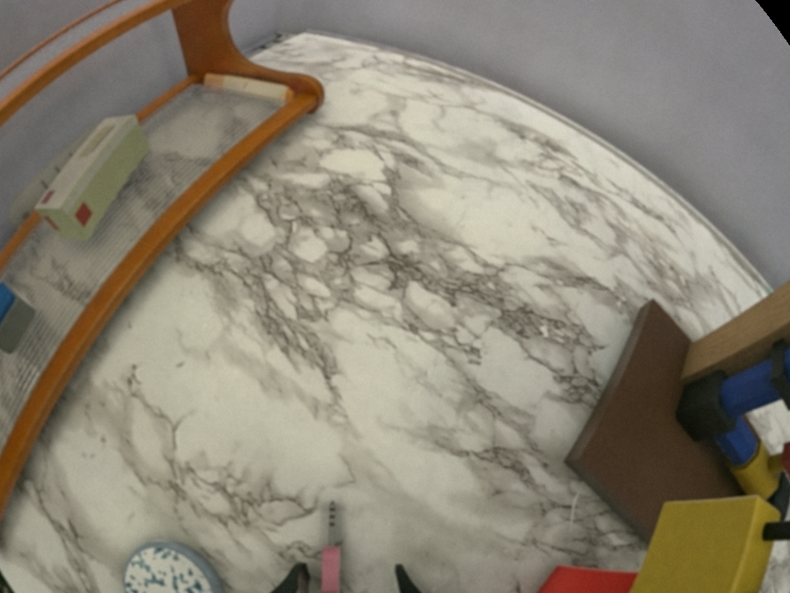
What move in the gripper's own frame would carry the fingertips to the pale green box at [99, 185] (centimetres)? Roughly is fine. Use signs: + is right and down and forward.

(-20, -25, 3)

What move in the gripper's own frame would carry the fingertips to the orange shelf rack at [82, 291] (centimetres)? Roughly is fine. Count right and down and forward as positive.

(-19, -16, 3)

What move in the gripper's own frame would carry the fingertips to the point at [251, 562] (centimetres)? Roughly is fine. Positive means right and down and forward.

(-5, 0, 2)

